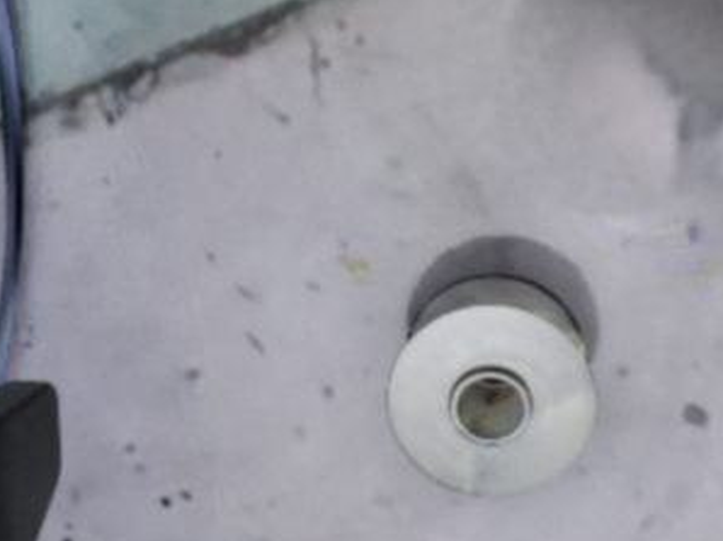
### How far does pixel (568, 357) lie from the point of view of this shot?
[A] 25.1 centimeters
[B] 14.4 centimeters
A

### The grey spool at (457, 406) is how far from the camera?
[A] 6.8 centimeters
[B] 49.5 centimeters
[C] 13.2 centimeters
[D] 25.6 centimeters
D

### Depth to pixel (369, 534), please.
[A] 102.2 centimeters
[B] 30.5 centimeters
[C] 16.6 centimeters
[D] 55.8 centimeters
B

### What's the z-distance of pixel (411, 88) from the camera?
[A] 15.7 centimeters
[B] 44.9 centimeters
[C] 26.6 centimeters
C

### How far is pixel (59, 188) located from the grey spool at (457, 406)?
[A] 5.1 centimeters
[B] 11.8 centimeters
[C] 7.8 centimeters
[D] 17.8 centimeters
B

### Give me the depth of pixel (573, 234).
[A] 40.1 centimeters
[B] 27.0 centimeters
B

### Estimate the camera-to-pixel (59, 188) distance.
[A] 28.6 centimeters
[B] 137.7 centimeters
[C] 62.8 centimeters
A

